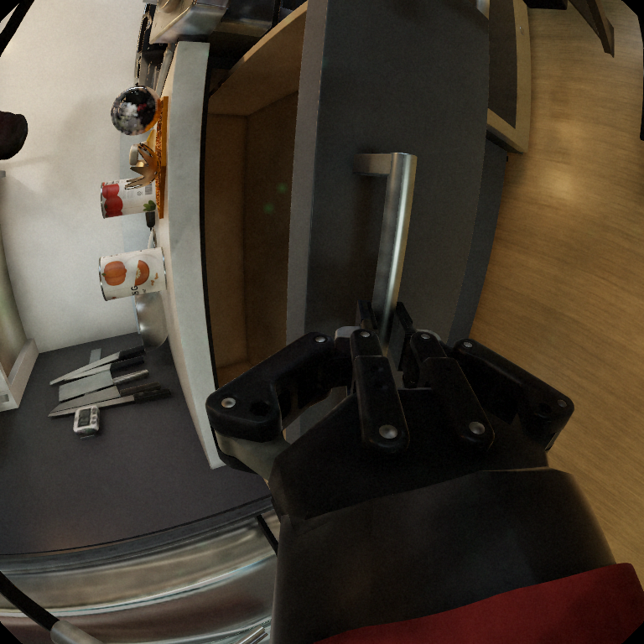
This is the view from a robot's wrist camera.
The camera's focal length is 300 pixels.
**Shift the hand to face the shiny rounded utensil: how much over and up or down? Tell me briefly.**
About 10.1 inches left and 7.1 inches up.

**How much should the hand move in the plane at right angles to the fingers to point right at the orange slab near (162, 139)? Tell me briefly.**
I'd say 8.7 inches left and 5.5 inches up.

**Which way must you shift to be aligned with the white pumpkin can near (135, 280): left or right? Tell me briefly.**
Hmm, left.

**Figure out whether the pasta server lies left or right of the hand. Tell me briefly.**
Easy: left.

**How far ahead of your fingertips is the shiny rounded utensil, counting only the way the gripper faces? Tell me briefly.**
That'd be 7.4 inches.

**How far must you still advance to be level with the orange slab near (162, 139)? Tell me briefly.**
It's 7.1 inches.

